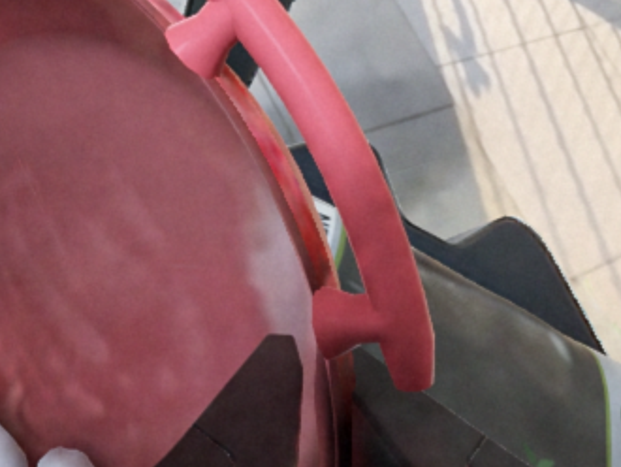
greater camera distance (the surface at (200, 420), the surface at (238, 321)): the surface at (238, 321)
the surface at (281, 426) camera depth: 0.076 m
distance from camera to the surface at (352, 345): 0.080 m
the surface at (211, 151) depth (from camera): 0.129 m
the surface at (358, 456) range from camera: 0.085 m
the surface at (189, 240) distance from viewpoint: 0.135 m
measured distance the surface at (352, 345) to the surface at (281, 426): 0.011 m
